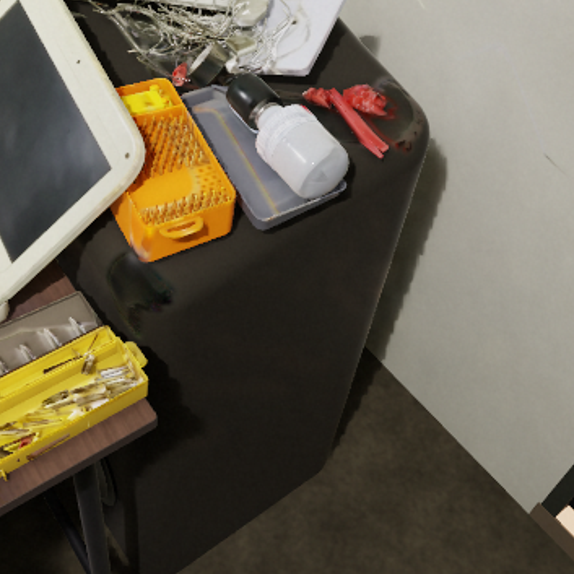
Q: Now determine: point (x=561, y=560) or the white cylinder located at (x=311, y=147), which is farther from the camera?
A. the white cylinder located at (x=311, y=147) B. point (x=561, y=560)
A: B.
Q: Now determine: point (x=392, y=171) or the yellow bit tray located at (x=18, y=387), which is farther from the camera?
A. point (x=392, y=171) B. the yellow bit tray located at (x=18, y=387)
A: A.
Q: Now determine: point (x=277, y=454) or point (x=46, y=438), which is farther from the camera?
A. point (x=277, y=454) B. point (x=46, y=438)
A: A.
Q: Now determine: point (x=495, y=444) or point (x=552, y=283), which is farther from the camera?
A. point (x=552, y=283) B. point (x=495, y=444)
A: B.
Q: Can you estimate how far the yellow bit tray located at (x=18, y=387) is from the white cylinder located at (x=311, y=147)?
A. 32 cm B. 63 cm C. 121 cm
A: A.
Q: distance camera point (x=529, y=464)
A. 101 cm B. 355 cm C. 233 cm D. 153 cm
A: D.
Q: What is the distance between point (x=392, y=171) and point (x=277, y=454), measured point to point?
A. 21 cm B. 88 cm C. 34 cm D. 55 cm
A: D.
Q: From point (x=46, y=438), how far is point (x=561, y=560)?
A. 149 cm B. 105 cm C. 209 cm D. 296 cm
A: B.
